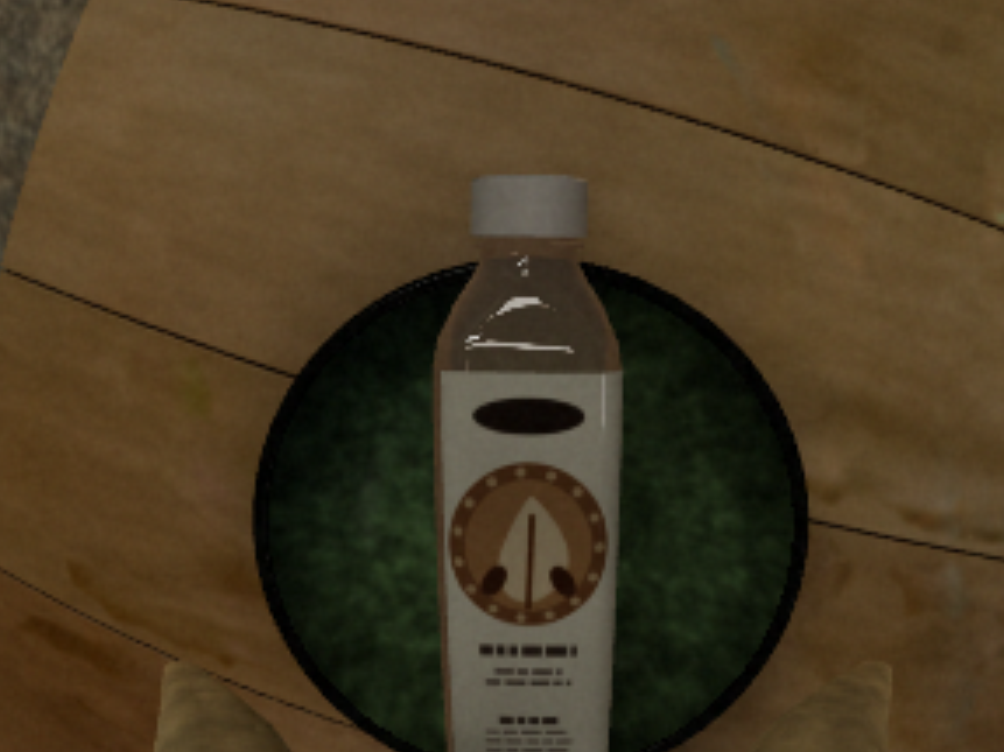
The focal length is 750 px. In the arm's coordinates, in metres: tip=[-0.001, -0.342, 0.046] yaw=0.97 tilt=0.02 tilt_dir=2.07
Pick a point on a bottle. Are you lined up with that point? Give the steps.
Bottle: pixel (495, 362)
Spot straight below the gripper: (528, 590)
Offset right in the image: about -0.010 m
Offset up in the image: about 0.071 m
Image right, in the arm's axes = (cos(yaw), sin(yaw)) = (cos(0.97), sin(0.97)) = (0.565, 0.825)
Image up, in the arm's axes = (-sin(yaw), cos(yaw)) = (-0.825, 0.565)
Move = offset right * image right + offset up * image up = -0.010 * (0.565, 0.825) + 0.071 * (-0.825, 0.565) = (-0.064, 0.032) m
Goal = tip + move = (-0.001, -0.342) + (-0.064, 0.032) = (-0.065, -0.310) m
Distance to move = sqrt((-0.064)^2 + 0.032^2) = 0.072 m
Lined up (within 0.02 m)? 0.072 >= 0.02, so no
